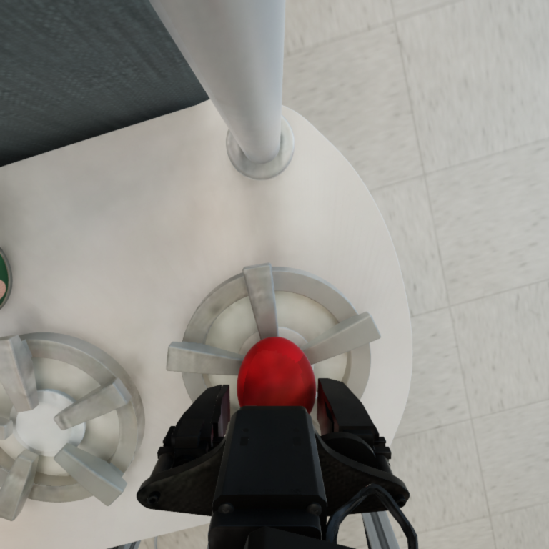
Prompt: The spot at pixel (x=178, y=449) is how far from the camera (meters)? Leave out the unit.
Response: 0.136

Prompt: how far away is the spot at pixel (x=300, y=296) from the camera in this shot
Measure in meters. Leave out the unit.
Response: 0.221

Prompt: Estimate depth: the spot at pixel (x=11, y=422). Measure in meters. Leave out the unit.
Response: 0.222

